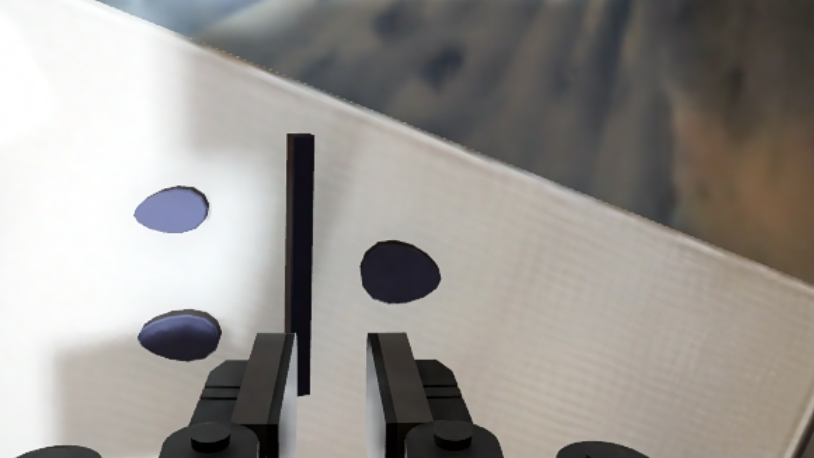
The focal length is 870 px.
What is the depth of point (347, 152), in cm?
16.9
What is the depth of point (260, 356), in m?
0.140
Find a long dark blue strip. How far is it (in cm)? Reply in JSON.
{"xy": [302, 197], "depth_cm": 16.5}
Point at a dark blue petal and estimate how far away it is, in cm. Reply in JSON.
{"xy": [180, 336], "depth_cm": 16.9}
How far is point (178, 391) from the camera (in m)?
0.176
